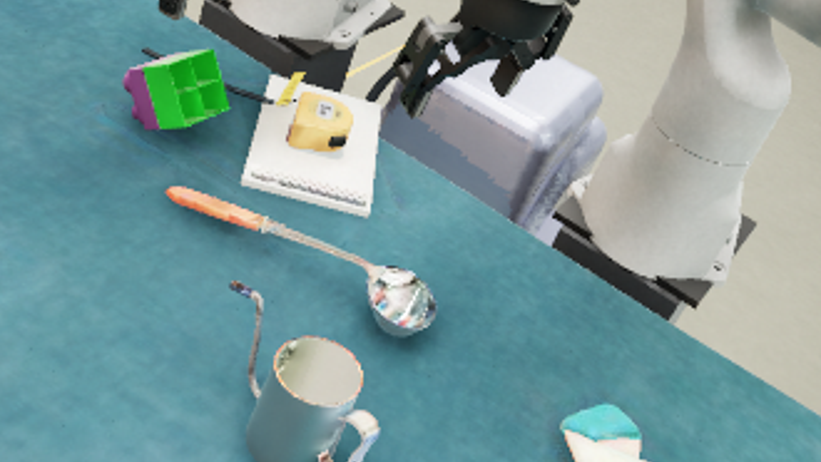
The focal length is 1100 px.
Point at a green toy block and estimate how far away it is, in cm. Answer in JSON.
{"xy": [202, 93], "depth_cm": 108.2}
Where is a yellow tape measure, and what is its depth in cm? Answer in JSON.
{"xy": [319, 125], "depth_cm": 107.8}
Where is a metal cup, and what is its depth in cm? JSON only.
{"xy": [304, 406], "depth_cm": 74.2}
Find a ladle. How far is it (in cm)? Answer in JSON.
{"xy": [411, 311], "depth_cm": 95.1}
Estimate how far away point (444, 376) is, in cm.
91.2
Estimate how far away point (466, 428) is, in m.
0.873
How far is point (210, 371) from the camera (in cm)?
84.3
